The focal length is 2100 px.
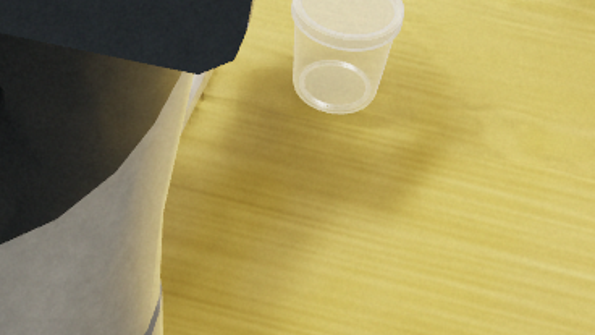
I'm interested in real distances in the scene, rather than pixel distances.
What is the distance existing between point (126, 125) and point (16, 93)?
0.059 m

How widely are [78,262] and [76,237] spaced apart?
0.010 m

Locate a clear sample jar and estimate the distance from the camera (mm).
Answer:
(345, 62), 1058 mm

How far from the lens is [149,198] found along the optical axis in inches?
26.73

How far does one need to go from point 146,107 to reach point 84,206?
0.119ft

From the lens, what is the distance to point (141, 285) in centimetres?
70.3

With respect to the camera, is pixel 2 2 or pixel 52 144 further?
pixel 52 144

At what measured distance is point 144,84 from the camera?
2.049ft

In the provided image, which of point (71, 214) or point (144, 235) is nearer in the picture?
point (71, 214)

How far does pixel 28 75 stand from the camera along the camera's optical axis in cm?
57.7

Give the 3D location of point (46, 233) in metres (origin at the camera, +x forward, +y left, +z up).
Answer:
(0.640, 0.076, -0.020)

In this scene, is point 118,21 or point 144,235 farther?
point 144,235

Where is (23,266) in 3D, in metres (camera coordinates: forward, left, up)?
(0.642, 0.083, -0.030)

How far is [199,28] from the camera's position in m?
0.439

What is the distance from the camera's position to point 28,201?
2.051 ft

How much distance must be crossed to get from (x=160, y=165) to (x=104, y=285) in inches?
1.67

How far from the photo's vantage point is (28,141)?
60.4 centimetres

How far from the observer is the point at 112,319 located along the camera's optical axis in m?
0.689
